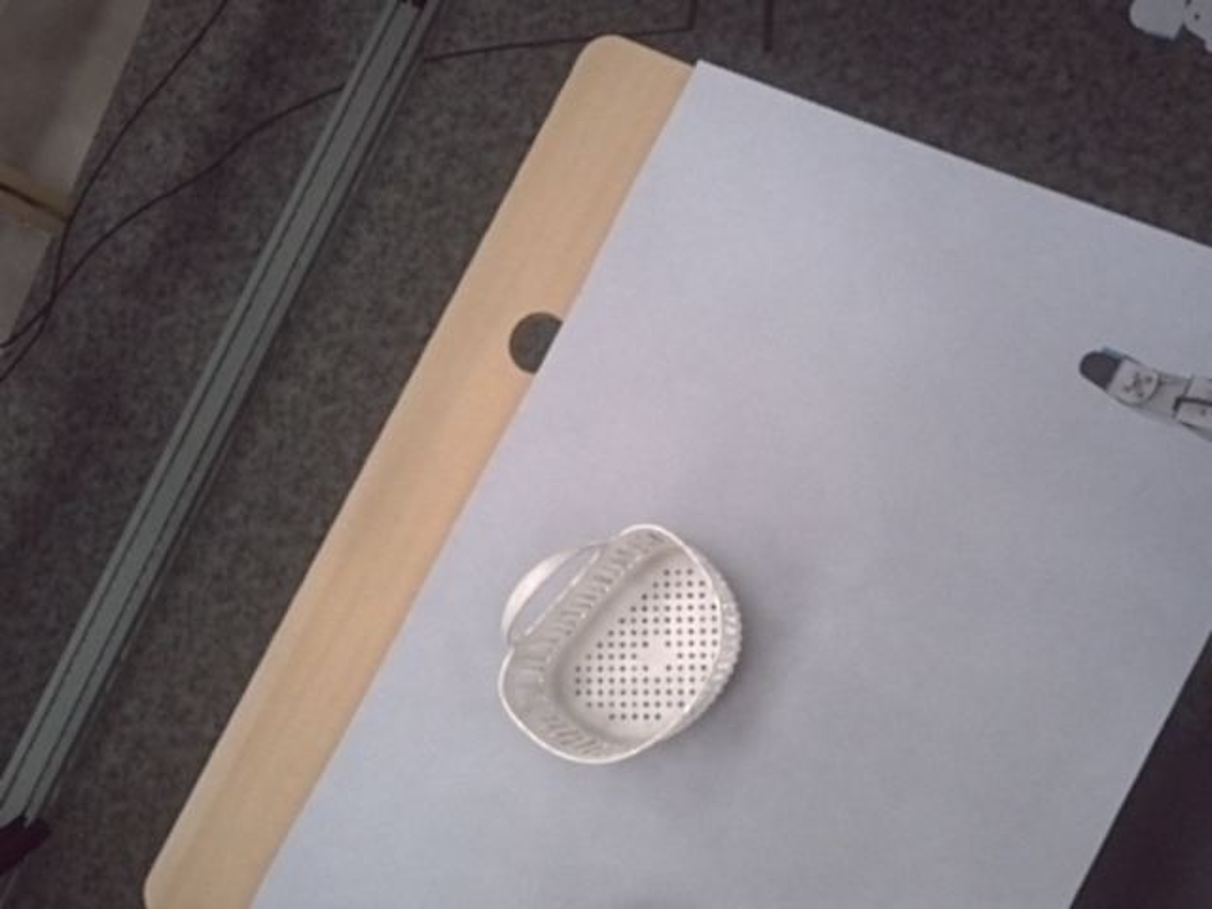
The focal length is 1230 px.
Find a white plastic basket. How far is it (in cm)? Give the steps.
Position in the image: (629, 586)
Opposite edges: (502, 700), (727, 588)
Size in the image = √((727 - 502)² + (700 - 588)²) = 251 px
Actual size ≈ 16.6 cm
Depth = focal length · actual size / size in the image = 1230 · 16.6 / 251 = 81.3 cm
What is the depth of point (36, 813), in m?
1.748
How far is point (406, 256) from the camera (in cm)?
177.5
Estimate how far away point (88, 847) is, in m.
1.760
